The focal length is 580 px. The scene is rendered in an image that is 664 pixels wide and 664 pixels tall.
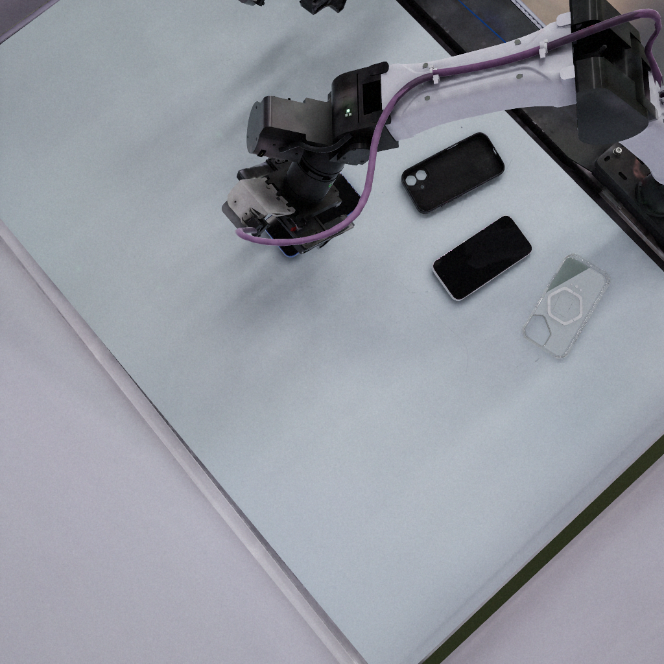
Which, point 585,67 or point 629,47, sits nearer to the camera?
point 585,67

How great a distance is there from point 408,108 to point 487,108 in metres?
0.08

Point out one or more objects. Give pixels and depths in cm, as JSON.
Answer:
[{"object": "black phone case", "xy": [447, 181], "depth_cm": 88.6}, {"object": "clear phone case", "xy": [580, 283], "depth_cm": 86.4}]

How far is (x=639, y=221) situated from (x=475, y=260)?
0.26 m

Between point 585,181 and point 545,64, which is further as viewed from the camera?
point 585,181

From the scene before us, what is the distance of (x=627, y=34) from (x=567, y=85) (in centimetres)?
9.0

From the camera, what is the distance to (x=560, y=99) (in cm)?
53.8

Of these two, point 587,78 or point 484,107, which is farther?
point 484,107

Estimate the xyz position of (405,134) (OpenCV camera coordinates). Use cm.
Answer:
(7.7, -20.7, 60.3)

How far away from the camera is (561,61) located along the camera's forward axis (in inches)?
20.12

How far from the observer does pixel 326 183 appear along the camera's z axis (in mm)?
706

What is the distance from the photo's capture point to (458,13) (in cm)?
93.2

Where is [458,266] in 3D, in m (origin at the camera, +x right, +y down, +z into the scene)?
(0.189, -0.098, 0.860)

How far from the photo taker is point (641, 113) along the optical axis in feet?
1.77

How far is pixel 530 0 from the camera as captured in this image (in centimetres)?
94.0

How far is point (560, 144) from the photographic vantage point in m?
0.90

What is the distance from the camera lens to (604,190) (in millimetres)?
888

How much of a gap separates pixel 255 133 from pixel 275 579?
0.60 meters
